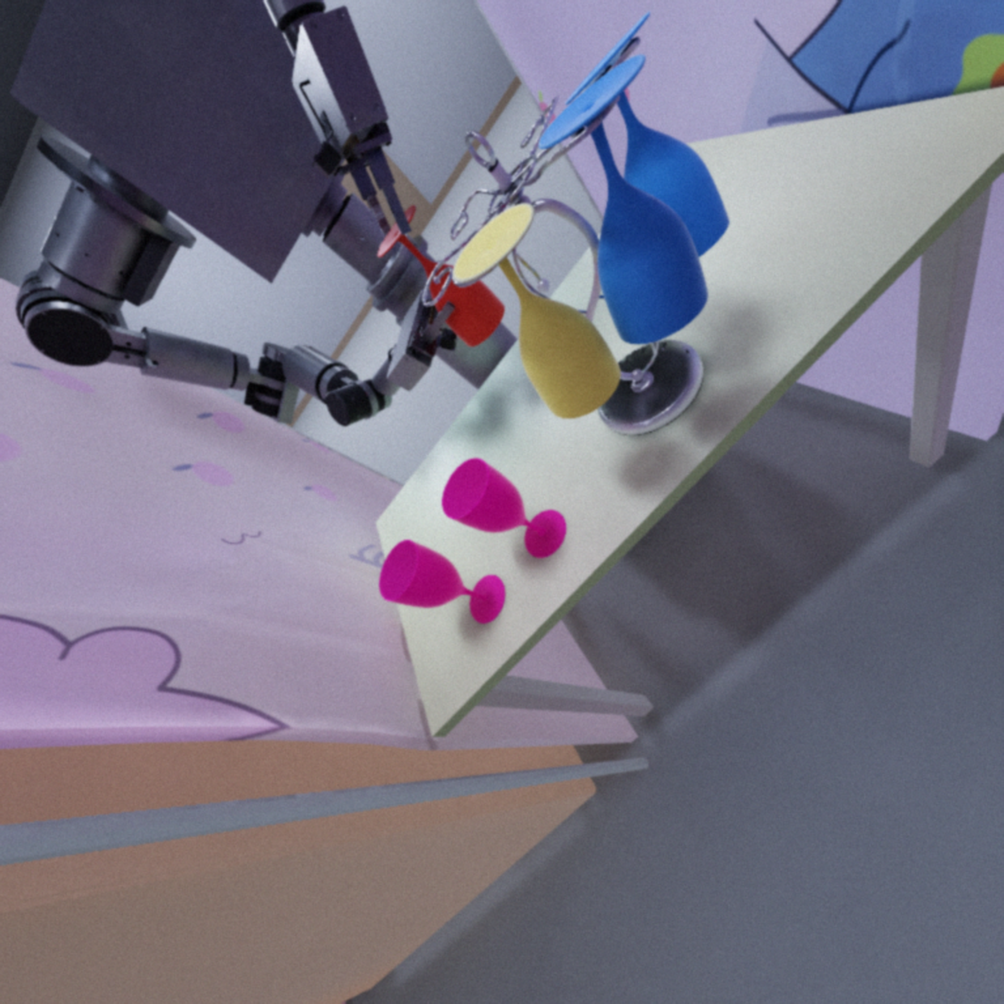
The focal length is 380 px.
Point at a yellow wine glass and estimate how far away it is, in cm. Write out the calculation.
Position in the image: (568, 375)
Edges: (484, 226), (586, 414)
Size in pixels = sqrt((586 - 484)**2 + (414 - 226)**2) = 214 px
True size ~ 18.0 cm
Depth = focal length * true size / size in pixels = 380 * 18.0 / 214 = 32.0 cm
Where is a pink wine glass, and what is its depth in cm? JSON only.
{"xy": [418, 570], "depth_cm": 46.6}
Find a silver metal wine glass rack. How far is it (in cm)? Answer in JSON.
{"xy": [633, 411], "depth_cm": 52.8}
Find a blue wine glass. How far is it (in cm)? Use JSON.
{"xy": [660, 262], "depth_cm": 29.7}
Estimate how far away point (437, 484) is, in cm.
83.3
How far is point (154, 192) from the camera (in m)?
0.542
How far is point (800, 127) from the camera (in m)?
0.550
